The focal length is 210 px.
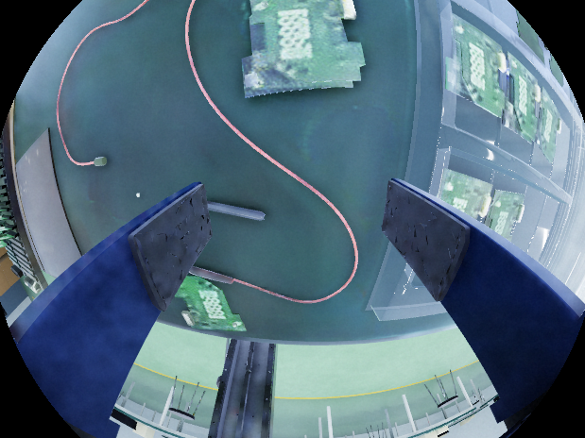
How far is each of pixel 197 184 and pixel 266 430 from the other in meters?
0.507

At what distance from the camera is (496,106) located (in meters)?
0.103

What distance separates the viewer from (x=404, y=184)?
0.076 metres

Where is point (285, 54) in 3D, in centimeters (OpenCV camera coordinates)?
(-0.5, -10.4, 10.5)

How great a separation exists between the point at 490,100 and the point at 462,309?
186 millimetres

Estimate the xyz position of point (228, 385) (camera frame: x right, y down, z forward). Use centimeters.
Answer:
(-16.8, 43.1, 40.8)

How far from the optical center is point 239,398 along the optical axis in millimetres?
387

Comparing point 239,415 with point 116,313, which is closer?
point 116,313

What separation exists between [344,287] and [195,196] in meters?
0.150

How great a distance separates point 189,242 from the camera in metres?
0.070

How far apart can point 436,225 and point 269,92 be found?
4.66 inches

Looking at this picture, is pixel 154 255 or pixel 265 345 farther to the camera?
pixel 265 345

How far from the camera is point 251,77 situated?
11.2 cm

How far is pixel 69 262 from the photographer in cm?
18.2

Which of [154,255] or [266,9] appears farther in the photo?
[266,9]

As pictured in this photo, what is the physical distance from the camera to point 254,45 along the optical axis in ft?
0.338

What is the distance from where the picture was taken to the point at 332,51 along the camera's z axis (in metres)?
0.103
